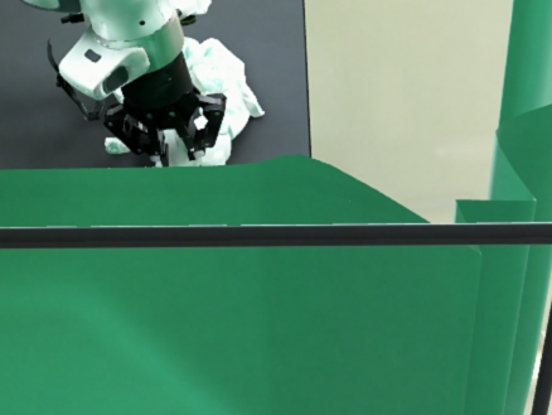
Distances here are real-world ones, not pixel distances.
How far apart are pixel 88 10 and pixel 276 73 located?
336 mm

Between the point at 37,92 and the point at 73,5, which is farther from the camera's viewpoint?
the point at 37,92

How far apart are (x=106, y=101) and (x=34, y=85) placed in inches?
3.44

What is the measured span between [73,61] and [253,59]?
0.318 metres

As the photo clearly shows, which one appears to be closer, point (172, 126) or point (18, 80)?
point (172, 126)

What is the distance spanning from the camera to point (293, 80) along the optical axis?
221.5 centimetres

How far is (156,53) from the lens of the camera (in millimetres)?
1961

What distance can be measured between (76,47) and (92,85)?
0.059 m

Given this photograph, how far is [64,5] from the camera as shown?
1.940 m

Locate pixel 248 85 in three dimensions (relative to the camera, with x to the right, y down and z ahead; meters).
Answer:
(-0.031, -0.140, 2.213)

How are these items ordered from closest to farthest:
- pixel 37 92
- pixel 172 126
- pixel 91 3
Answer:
pixel 91 3
pixel 172 126
pixel 37 92

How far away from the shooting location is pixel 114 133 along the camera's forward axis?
2079mm

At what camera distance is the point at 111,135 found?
7.146ft

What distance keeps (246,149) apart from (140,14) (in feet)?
0.935

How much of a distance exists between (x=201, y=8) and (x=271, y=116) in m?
0.194

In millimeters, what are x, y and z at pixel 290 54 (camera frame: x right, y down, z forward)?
(17, -177, 2236)

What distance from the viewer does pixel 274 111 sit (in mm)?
2191

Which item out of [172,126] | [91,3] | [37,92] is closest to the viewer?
[91,3]

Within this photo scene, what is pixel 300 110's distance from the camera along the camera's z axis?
7.189 ft

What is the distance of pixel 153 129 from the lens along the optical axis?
2.067 metres

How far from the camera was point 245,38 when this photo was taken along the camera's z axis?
2.251m

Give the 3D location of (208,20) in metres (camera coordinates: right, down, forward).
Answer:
(-0.079, -0.219, 2.267)

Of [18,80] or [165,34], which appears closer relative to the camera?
[165,34]
